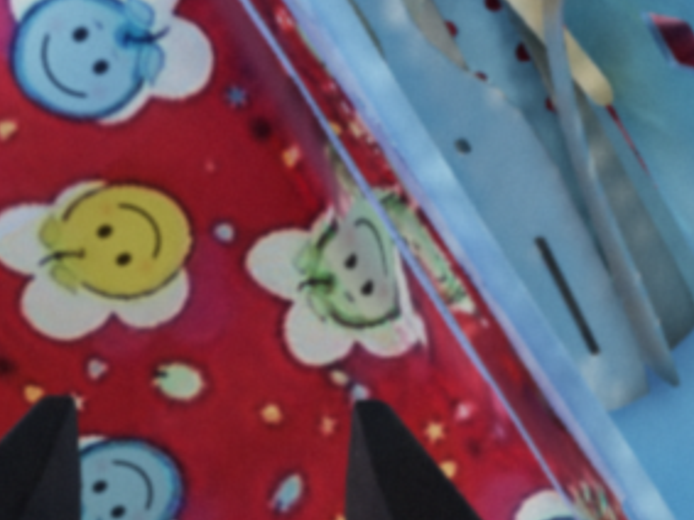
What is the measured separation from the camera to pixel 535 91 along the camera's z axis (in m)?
0.264

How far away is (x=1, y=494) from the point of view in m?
0.083

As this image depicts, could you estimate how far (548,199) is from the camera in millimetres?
242

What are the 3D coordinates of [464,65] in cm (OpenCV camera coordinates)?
(2.5, -4.2, 24.9)

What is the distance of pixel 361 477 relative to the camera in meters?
0.100

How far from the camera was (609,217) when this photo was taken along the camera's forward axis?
0.783 feet

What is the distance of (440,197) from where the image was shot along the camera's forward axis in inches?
5.27

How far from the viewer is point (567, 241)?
0.249 meters

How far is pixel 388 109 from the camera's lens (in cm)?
12.9

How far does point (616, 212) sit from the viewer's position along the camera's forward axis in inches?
10.49
